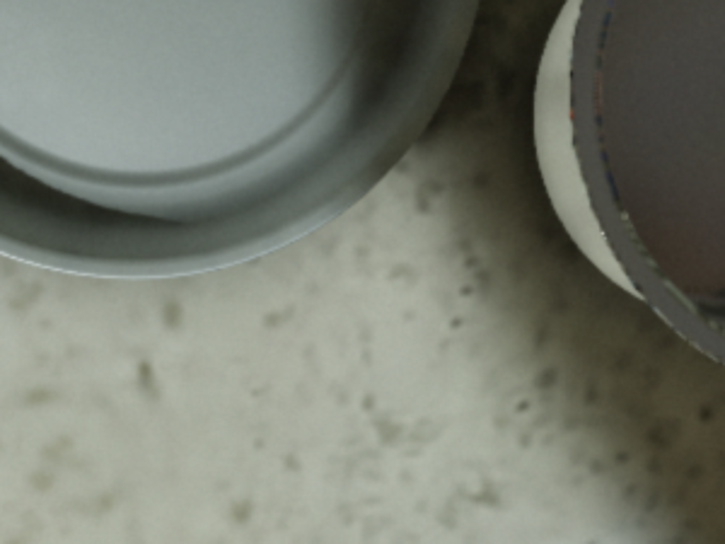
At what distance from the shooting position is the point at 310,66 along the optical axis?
12.95 inches

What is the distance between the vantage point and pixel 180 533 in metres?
0.336

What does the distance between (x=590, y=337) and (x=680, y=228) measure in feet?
0.098

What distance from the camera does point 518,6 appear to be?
1.105 ft

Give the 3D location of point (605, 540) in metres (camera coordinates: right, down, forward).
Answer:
(0.053, 0.058, 0.343)

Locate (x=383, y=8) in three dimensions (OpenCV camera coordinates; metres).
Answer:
(0.004, -0.053, 0.328)

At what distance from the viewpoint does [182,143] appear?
32.8 cm

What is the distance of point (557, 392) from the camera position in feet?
1.118

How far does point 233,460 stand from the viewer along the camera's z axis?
33.6 cm

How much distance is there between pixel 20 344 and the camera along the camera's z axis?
0.332 meters

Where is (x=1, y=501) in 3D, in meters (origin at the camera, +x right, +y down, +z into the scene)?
(-0.075, 0.048, 0.333)

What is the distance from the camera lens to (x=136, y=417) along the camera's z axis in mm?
335

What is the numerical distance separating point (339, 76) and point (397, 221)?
3.2 centimetres

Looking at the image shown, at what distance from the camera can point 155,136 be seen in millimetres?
327
